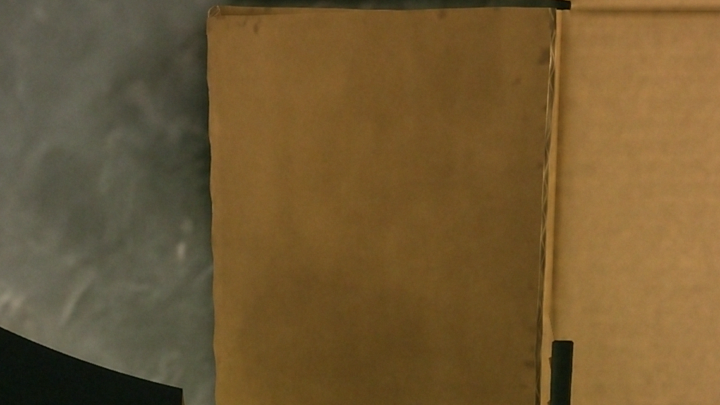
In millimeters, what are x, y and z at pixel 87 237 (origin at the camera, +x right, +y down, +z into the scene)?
(-51, 6, 173)

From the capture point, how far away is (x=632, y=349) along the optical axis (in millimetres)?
171

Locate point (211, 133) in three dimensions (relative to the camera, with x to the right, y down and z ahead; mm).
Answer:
(-23, -11, 145)

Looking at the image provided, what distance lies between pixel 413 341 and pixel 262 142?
1.47 inches

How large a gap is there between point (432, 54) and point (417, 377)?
43 mm

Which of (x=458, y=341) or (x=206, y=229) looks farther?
(x=206, y=229)

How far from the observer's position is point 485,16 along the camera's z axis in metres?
0.112

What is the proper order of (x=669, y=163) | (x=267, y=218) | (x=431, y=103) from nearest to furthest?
(x=431, y=103) → (x=267, y=218) → (x=669, y=163)

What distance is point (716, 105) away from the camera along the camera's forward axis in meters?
0.164

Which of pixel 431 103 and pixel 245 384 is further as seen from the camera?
pixel 245 384

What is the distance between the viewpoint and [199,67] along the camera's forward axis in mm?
167

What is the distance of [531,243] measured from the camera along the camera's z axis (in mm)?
112

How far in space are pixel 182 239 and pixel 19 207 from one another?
3.1 centimetres

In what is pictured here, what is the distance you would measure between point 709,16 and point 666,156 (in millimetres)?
25

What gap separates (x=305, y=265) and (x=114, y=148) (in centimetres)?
5.4

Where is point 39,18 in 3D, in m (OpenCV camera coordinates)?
(-0.057, -0.033, 0.166)

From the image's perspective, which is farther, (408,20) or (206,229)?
(206,229)

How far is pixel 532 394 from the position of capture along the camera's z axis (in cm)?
11.5

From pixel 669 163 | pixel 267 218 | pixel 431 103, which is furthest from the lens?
pixel 669 163

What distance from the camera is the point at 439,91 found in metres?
0.117

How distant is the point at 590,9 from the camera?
0.162 meters

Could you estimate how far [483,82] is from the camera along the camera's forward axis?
0.371ft

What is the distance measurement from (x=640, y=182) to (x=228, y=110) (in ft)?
0.247
